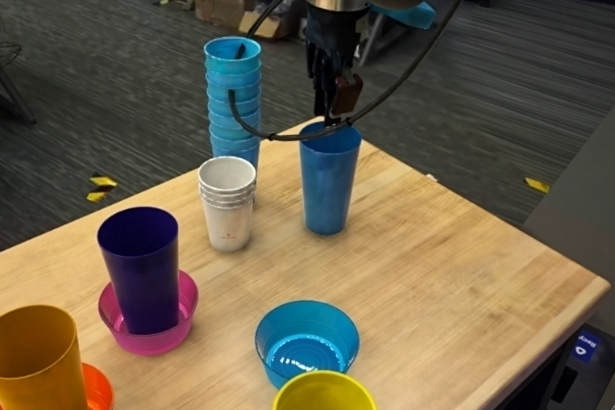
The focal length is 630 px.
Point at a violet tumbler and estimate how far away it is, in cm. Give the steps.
Location: (141, 298)
Edge pixels: (107, 271), (178, 270)
Span in the image = sqrt((178 - 107)^2 + (271 - 270)^2) = 71 px
True span: about 7.9 cm
Depth = focal length * true span / span in the image = 630 * 7.9 / 71 = 70.1 cm
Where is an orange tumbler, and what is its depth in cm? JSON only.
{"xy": [43, 357], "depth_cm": 65.0}
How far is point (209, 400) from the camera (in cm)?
71.4
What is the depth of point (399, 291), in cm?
85.7
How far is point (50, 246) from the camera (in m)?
0.910
